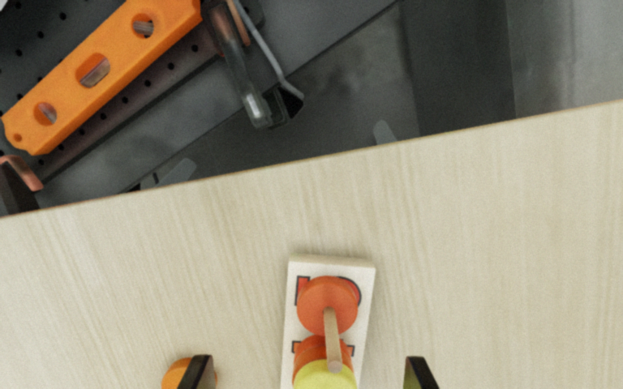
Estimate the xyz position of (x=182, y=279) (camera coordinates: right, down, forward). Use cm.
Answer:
(-8.6, 5.7, 19.5)

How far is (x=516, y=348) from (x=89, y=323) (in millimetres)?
299

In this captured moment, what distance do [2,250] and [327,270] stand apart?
0.212 m

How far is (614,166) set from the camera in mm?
174

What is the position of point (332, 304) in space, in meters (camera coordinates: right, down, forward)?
(0.013, 0.064, 0.172)

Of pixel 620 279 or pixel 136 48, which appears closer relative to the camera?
pixel 620 279

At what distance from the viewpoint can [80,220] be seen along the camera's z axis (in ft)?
0.609

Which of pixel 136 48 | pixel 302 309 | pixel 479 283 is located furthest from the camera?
pixel 136 48

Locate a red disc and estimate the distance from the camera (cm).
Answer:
(313,291), 17.0 cm

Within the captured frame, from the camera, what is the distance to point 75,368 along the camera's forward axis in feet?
0.700

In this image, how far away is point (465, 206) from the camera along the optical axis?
0.181 meters

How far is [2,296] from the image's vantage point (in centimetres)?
19.9

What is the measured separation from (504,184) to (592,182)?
0.053 meters

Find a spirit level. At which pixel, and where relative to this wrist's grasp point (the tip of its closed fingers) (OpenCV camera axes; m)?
(62, 111), offset (-0.202, -0.139, 0.105)

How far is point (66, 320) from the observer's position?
8.02 inches

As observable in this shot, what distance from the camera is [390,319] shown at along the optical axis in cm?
20.1

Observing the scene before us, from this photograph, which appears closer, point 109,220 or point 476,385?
point 109,220

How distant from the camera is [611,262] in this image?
7.43 inches

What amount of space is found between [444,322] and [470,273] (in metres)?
0.039
